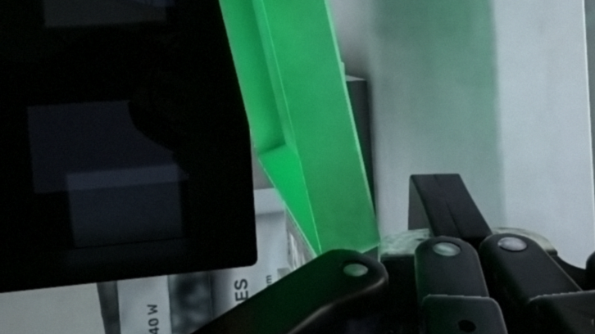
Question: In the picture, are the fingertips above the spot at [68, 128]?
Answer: no

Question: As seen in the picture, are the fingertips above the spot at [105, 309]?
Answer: yes

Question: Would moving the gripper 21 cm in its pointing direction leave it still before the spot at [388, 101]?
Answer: no

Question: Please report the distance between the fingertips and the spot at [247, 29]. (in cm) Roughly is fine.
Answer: 14 cm

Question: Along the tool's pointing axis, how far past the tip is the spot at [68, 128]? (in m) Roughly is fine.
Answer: 0.23 m

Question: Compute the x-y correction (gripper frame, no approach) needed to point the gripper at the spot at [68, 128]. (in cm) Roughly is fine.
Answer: left 18 cm, down 6 cm

